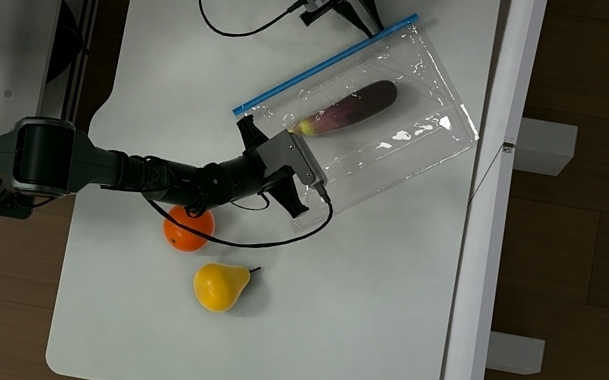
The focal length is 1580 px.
the spot at (489, 226) observed depth - 197 centimetres
Euclidean the yellow fruit at pixel (215, 285)–the spot at (115, 310) - 18 centimetres
camera-to-yellow fruit at pixel (215, 285) distance - 234 centimetres
camera-to-spot at (115, 310) distance - 241 centimetres
nearest pick (the spot at (168, 151), the spot at (520, 357)) - the spot at (168, 151)
